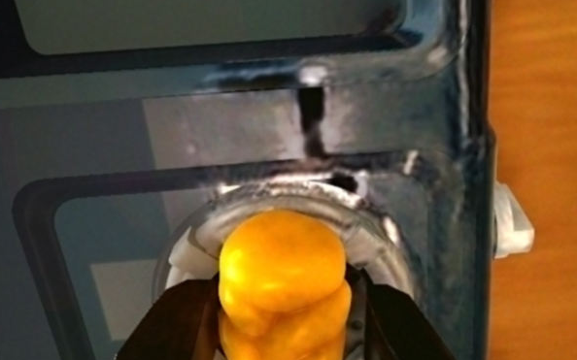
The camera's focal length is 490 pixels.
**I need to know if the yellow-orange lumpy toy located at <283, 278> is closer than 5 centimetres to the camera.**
No

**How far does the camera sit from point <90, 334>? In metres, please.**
0.173 metres

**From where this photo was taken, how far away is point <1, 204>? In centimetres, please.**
15.2 centimetres

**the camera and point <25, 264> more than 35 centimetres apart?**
No

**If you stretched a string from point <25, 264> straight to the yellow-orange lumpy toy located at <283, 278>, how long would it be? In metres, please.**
0.091 metres

